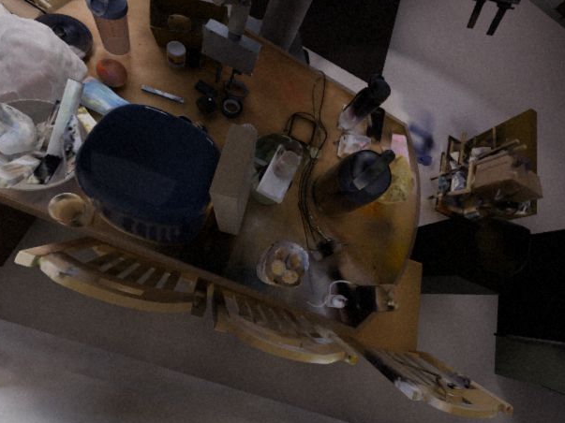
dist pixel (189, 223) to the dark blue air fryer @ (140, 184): 115 millimeters
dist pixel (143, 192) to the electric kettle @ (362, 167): 518 millimeters
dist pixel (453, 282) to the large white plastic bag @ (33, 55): 1724 millimeters
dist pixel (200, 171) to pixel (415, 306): 1210 millimeters
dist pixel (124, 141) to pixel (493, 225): 1430 millimeters
